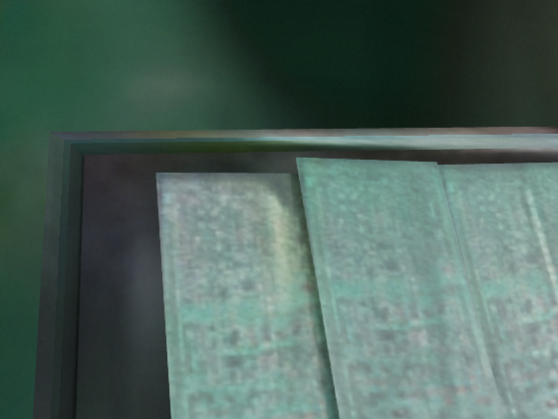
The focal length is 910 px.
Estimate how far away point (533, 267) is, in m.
0.430
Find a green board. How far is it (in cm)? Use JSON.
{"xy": [426, 326], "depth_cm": 40.3}
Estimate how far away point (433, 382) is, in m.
0.388
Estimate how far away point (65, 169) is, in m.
0.447
